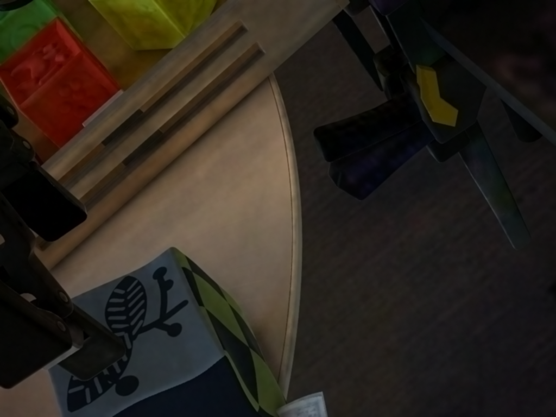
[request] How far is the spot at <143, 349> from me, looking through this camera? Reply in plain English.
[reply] 425 millimetres.
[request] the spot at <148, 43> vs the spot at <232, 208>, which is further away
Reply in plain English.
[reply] That would be the spot at <148, 43>.
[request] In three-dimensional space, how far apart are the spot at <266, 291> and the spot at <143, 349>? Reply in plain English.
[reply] My estimate is 103 millimetres.
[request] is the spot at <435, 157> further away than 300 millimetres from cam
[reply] yes
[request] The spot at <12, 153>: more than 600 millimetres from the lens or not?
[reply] no
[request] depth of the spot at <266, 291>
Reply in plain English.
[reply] Around 513 millimetres.
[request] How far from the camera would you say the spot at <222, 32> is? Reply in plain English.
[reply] It's 571 millimetres away.
